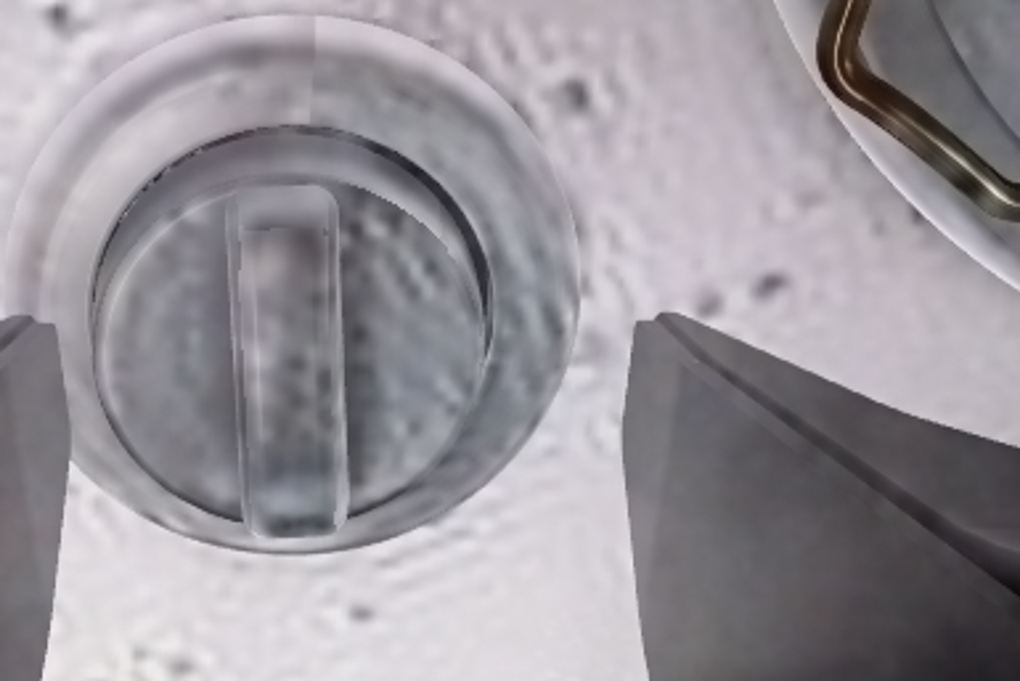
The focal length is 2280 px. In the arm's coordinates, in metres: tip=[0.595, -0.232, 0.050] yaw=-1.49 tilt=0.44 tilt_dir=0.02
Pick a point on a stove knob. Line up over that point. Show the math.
Stove knob: pixel (332, 324)
Where the gripper would land: (324, 8)
Offset right in the picture ≈ 0.000 m
Offset up in the picture ≈ -0.023 m
Picture right, in the arm's axes = (cos(yaw), sin(yaw)) = (cos(-1.49), sin(-1.49)) = (0.081, -0.997)
Picture up, in the arm's axes = (-sin(yaw), cos(yaw)) = (0.997, 0.081)
Move = offset right × picture right + offset up × picture up = 0.000 × (0.081, -0.997) + (-0.023) × (0.997, 0.081) = (-0.023, -0.002) m
Target = tip + move = (0.595, -0.232) + (-0.023, -0.002) = (0.572, -0.234) m
Distance to move = √((-0.023)² + (-0.002)²) = 0.023 m
Lined up to begin with (within 0.02 m)? 0.023 ≥ 0.02, so no
